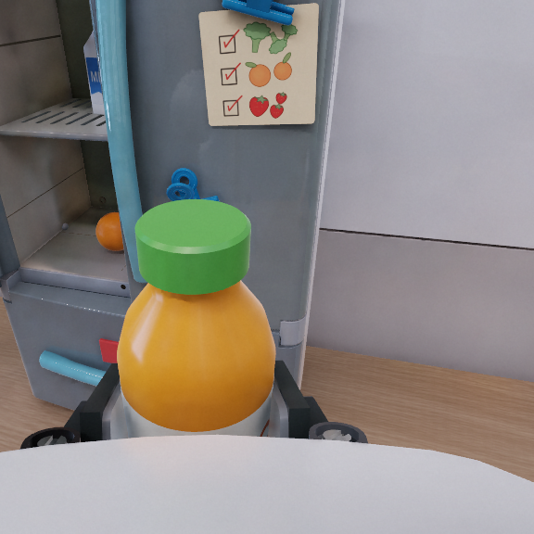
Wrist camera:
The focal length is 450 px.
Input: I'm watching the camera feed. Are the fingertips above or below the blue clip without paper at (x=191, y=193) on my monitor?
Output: below
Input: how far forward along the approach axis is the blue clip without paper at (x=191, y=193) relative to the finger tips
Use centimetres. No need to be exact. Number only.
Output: 24
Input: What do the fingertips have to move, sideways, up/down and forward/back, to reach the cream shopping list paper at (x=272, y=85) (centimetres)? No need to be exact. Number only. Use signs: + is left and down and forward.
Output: (-5, -16, 21)
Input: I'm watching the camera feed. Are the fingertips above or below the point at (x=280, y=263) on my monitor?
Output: below
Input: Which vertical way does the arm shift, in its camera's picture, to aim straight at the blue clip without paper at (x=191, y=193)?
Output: up
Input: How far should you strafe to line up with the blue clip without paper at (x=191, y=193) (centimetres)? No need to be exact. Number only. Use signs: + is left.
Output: 1
